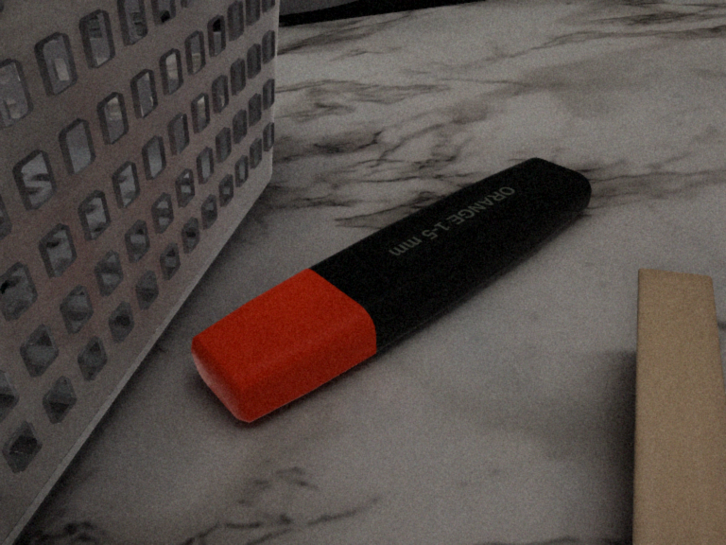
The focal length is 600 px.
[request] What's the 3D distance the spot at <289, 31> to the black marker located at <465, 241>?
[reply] approx. 9.6 inches
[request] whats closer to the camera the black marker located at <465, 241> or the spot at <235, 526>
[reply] the spot at <235, 526>
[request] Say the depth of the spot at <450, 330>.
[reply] approx. 5.7 inches
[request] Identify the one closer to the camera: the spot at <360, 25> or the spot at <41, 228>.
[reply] the spot at <41, 228>
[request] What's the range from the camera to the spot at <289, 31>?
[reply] approx. 13.5 inches
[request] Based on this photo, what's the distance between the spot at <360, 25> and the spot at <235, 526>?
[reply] approx. 11.4 inches
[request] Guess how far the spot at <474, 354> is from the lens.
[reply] approx. 5.4 inches
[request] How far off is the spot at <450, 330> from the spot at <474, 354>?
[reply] approx. 0.4 inches
